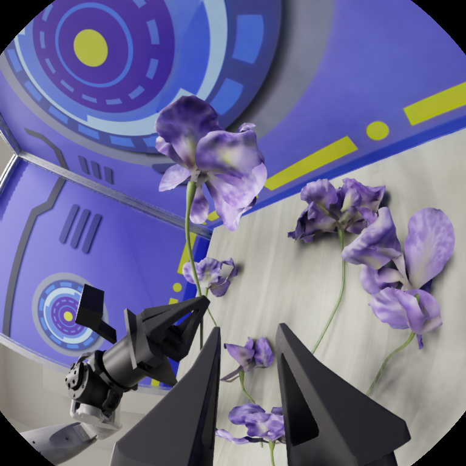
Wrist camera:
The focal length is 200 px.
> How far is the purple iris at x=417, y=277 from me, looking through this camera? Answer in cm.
~11.9cm
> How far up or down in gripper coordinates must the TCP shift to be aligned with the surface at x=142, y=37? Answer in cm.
up 25.0cm
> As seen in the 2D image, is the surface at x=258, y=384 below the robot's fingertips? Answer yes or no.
yes
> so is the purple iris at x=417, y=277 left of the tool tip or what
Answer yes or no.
no
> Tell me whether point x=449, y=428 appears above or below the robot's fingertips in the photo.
below
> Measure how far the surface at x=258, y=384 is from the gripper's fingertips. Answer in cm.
~30.7cm
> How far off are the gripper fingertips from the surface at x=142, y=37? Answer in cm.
~33.0cm
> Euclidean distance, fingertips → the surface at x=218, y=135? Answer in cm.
~13.5cm
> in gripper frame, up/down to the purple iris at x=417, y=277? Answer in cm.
up 0.3cm
